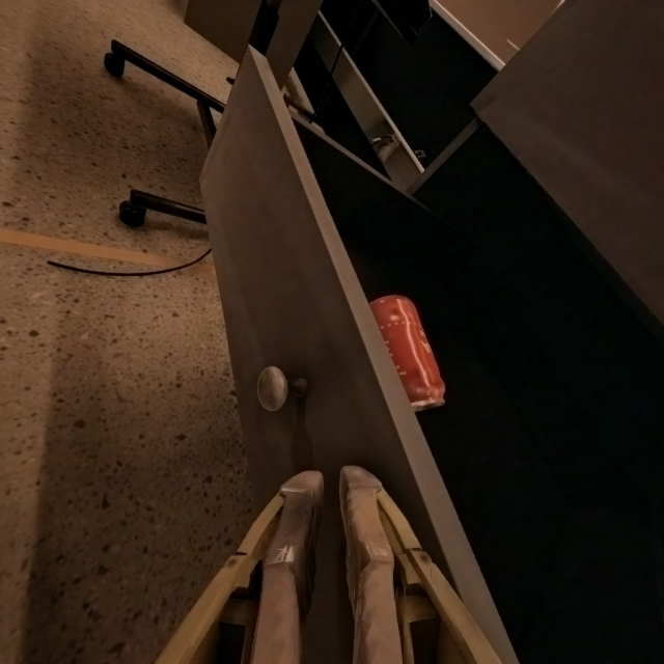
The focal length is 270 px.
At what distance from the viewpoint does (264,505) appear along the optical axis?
0.608 ft

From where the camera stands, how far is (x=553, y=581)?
11.85 inches

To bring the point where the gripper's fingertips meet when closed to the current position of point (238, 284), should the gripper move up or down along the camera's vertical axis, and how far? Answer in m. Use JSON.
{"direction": "up", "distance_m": 0.113}

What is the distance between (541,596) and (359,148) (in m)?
1.79

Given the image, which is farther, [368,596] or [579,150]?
[579,150]

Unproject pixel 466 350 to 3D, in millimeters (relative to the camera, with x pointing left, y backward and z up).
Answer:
(-252, -504, -34)

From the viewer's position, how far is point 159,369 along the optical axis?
54.0 centimetres

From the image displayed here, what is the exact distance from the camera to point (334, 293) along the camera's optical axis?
142 mm

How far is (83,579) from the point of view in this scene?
361 mm

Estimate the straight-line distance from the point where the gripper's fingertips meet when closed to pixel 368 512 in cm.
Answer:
3.6

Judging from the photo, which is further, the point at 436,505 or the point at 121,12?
the point at 121,12

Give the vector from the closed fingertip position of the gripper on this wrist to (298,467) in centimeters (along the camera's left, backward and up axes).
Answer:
(2.0, -3.8, -0.9)

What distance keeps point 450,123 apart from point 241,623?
1.52 meters

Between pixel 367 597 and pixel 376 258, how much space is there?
437mm

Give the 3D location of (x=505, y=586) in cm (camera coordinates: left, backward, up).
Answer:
(-17.1, -26.4, -25.0)

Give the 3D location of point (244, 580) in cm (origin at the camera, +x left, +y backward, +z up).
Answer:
(2.4, -7.3, -6.7)

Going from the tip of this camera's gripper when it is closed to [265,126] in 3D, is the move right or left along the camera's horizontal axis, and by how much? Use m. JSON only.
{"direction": "left", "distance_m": 0.052}

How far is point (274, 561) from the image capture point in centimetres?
7.5

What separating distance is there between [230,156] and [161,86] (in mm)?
1192

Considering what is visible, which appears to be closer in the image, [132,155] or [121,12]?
[132,155]

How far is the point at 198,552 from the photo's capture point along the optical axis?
444 mm

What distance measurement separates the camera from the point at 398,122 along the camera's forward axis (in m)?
1.32

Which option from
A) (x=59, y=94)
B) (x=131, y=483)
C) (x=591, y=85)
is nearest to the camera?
(x=591, y=85)

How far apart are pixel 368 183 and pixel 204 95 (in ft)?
3.54

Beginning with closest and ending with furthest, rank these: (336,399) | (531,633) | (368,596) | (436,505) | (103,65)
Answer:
(368,596) < (436,505) < (336,399) < (531,633) < (103,65)

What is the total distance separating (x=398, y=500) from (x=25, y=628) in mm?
526

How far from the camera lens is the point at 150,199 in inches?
24.39
